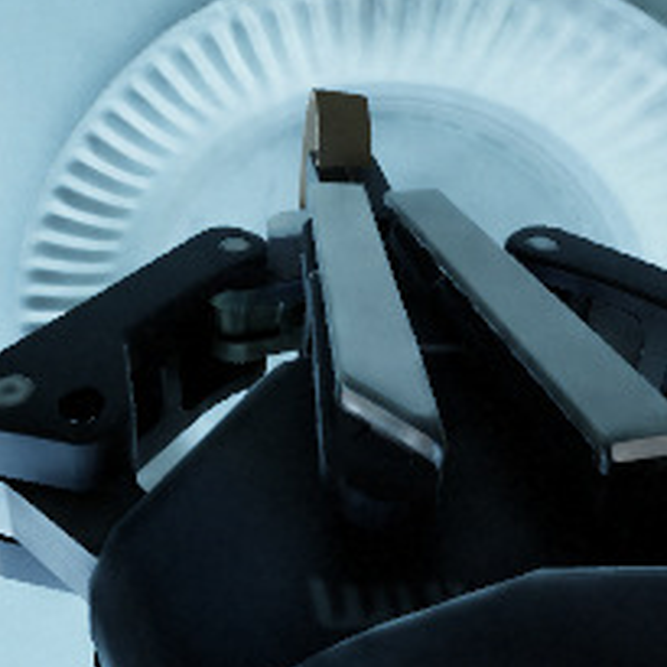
* **nearer the camera, the surface at 512,99 or the surface at 281,538:** the surface at 281,538
* **the surface at 512,99 to the rubber band located at 340,115 straight line:** 7.0 cm
* **viewer distance to the rubber band located at 340,115:** 15.3 cm
